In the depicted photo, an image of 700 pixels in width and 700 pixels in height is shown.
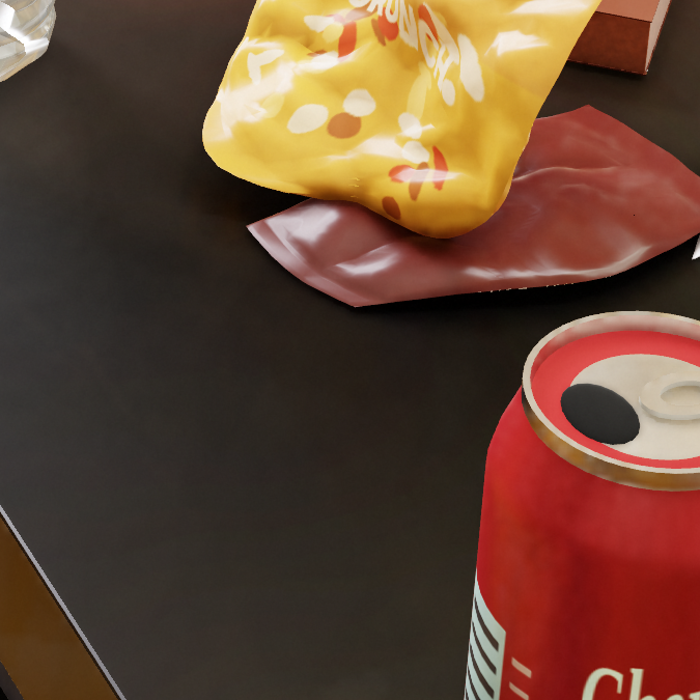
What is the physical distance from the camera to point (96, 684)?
74.2 centimetres

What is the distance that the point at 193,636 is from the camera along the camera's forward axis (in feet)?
2.46

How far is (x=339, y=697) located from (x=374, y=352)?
0.14 meters

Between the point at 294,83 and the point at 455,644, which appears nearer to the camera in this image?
the point at 455,644

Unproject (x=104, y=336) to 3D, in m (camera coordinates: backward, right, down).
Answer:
(-0.842, -0.066, -0.004)

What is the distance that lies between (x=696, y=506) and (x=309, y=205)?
290 millimetres

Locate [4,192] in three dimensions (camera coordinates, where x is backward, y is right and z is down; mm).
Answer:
(-895, -99, -45)

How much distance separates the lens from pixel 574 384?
0.64m

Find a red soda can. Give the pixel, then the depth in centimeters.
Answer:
[674,485], 61.4 centimeters

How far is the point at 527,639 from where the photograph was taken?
642 millimetres

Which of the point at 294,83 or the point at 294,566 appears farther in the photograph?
the point at 294,83

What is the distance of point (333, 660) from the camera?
745 mm

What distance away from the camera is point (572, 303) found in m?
0.87

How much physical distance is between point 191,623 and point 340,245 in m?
0.16

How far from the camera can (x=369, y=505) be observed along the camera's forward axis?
79.2cm

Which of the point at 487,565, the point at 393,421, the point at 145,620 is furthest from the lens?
the point at 393,421

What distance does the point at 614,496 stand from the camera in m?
0.62
